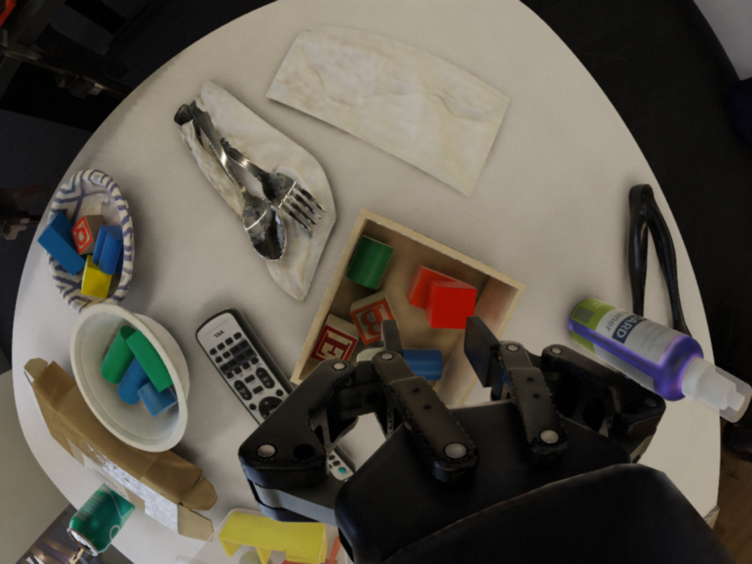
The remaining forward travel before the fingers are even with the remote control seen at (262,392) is 8 centimetres.
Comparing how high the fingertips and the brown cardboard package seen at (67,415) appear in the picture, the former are higher.
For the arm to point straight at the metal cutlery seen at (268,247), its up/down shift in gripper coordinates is 3 centimetres up.
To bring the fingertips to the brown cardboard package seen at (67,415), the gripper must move 38 centimetres left, 14 centimetres down and 4 centimetres forward.
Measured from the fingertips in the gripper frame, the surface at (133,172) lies 27 centimetres left, 11 centimetres up and 13 centimetres forward.
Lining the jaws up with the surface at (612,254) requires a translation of 22 centimetres right and 2 centimetres up.
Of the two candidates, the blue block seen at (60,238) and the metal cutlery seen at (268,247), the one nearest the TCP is the metal cutlery.
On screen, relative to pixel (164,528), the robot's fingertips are higher.
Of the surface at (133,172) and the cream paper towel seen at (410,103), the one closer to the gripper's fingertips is the cream paper towel seen at (410,103).
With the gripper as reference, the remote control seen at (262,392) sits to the left.
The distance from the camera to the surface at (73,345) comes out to 22 centimetres.
